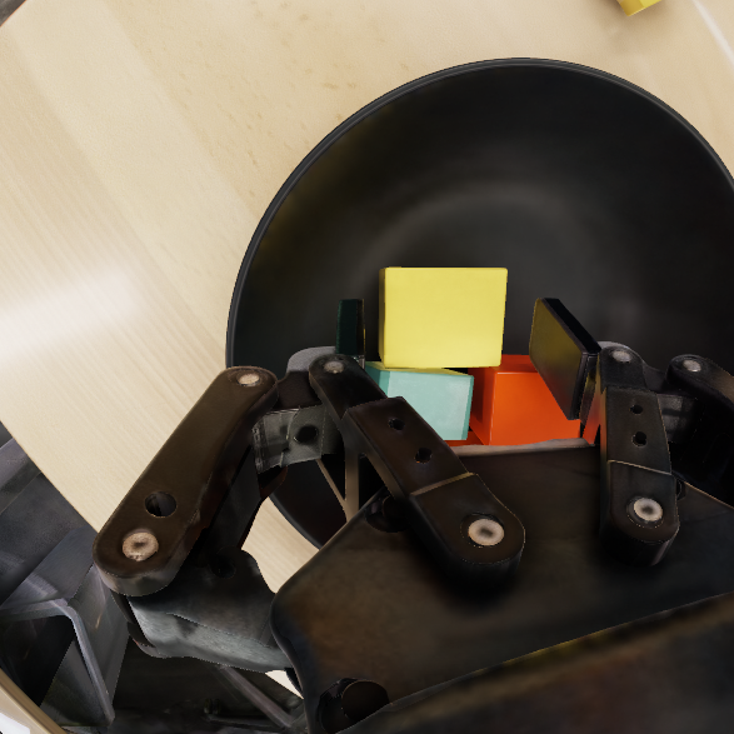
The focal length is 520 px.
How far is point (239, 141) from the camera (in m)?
0.179
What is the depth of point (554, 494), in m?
0.079
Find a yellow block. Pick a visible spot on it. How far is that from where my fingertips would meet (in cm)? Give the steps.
Where the fingertips would meet: at (445, 324), depth: about 16.4 cm
Yellow block: at (413, 310), depth: about 16.0 cm
Forward = object depth - fingertip depth = 16.0 - 16.4 = -0.4 cm
Right of the fingertips: about -1.1 cm
Down from the fingertips: about -0.5 cm
Straight-line distance = sqrt(forward^2 + right^2 + down^2) = sqrt((-0.4)^2 + (-1.1)^2 + (-0.5)^2) = 1.3 cm
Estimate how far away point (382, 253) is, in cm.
18.7
